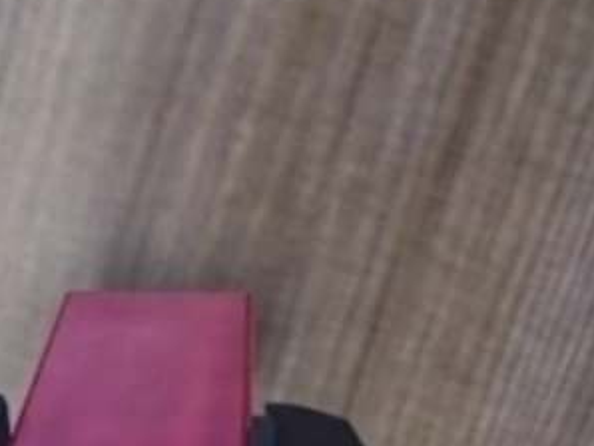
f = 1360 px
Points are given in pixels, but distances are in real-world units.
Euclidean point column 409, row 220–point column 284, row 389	3.6 centimetres
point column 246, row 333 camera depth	19.1 centimetres
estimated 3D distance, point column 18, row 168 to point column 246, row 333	5.2 centimetres
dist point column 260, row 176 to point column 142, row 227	2.1 centimetres
